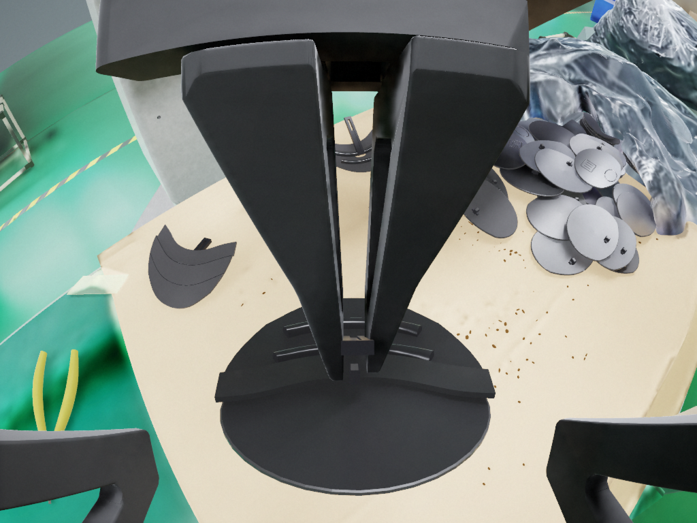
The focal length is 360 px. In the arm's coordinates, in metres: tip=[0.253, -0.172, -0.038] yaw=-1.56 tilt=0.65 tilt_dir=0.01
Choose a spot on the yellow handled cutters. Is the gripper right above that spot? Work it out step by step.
Yellow handled cutters: at (59, 425)
Spot straight below the gripper: (350, 473)
Offset right in the image ≈ -0.215 m
Offset up in the image ≈ 0.007 m
Image right, in the arm's axes = (cos(yaw), sin(yaw)) = (cos(-1.56), sin(-1.56)) = (0.011, -1.000)
Image up, in the arm's axes = (-sin(yaw), cos(yaw)) = (1.000, 0.011)
Move = offset right × image right + offset up × image up = -0.215 × (0.011, -1.000) + 0.007 × (1.000, 0.011) = (0.005, 0.215) m
Goal = tip + move = (0.253, -0.172) + (0.005, 0.215) = (0.258, 0.043) m
Length of the move = √(0.005² + 0.215²) = 0.215 m
Lined up (within 0.02 m)? 0.215 ≥ 0.02, so no
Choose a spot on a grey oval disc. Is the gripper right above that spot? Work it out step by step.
Grey oval disc: at (604, 166)
Spot straight below the gripper: (350, 473)
Offset right in the image ≈ 0.279 m
Offset up in the image ≈ 0.264 m
Image right, in the arm's axes = (cos(yaw), sin(yaw)) = (cos(-1.56), sin(-1.56)) = (0.011, -1.000)
Image up, in the arm's axes = (-sin(yaw), cos(yaw)) = (1.000, 0.011)
Move = offset right × image right + offset up × image up = 0.279 × (0.011, -1.000) + 0.264 × (1.000, 0.011) = (0.267, -0.276) m
Goal = tip + move = (0.253, -0.172) + (0.267, -0.276) = (0.520, -0.448) m
Length of the move = √(0.267² + (-0.276)²) = 0.384 m
Lined up (within 0.02 m)? 0.384 ≥ 0.02, so no
